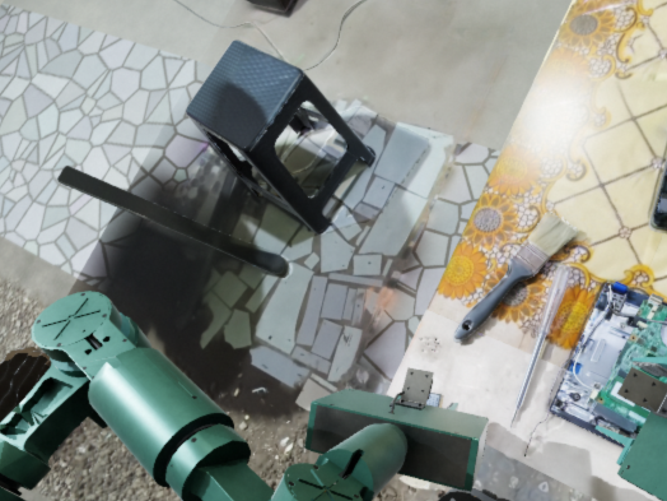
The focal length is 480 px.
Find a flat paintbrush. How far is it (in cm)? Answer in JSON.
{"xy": [551, 230], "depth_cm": 60.5}
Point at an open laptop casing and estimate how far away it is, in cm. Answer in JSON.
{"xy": [577, 398], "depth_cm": 55.0}
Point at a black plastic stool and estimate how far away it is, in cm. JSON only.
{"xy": [256, 94], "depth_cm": 135.0}
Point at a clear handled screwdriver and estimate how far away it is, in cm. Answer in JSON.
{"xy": [560, 274], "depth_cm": 58.1}
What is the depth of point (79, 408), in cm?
40.1
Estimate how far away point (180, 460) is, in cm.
29.4
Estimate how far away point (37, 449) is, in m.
0.374
